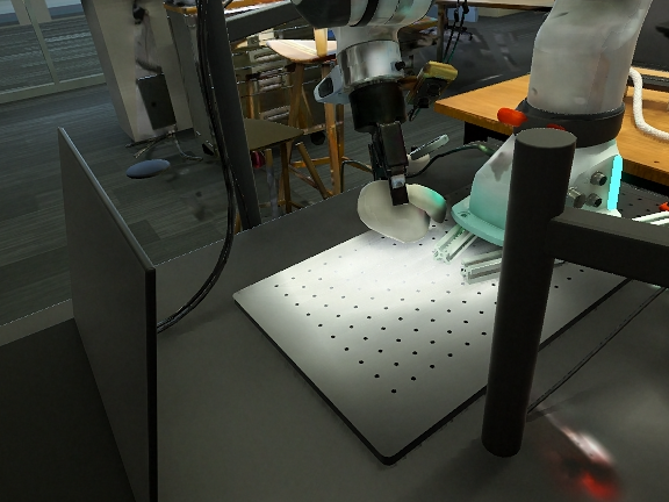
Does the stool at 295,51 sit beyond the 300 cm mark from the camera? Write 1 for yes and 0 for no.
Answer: 0
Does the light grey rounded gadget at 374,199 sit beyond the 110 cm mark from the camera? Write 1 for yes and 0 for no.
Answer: 0
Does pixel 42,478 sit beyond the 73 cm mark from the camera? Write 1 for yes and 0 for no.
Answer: 0
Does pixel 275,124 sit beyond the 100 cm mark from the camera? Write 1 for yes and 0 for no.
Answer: 1
